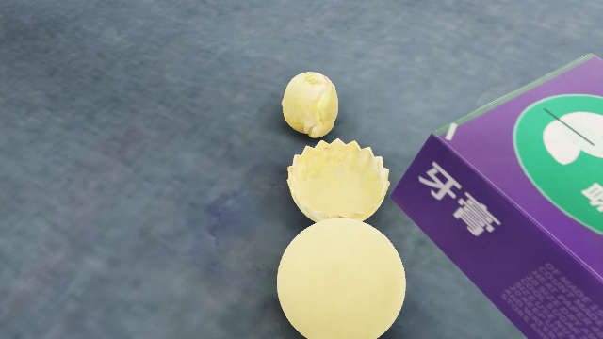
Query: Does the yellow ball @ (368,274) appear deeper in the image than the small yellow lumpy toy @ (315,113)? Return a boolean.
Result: false
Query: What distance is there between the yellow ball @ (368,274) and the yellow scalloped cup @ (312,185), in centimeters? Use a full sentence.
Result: Taking depth into account, the yellow ball @ (368,274) and the yellow scalloped cup @ (312,185) are 9.0 centimeters apart.
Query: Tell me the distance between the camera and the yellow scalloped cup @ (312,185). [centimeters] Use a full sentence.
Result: From the lens, the yellow scalloped cup @ (312,185) is about 29.8 centimeters away.
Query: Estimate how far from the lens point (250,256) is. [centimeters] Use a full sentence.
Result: As far as I can tell, point (250,256) is 27.7 centimeters from the camera.
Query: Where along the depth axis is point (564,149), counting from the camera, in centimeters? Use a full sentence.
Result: The depth of point (564,149) is 13.6 centimeters.
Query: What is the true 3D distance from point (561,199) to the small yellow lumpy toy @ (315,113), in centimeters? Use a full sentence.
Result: Measured point to point, point (561,199) and the small yellow lumpy toy @ (315,113) are 19.7 centimeters apart.
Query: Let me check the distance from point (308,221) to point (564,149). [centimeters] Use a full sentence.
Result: Measured in 3D, the distance from point (308,221) to point (564,149) is 16.7 centimeters.
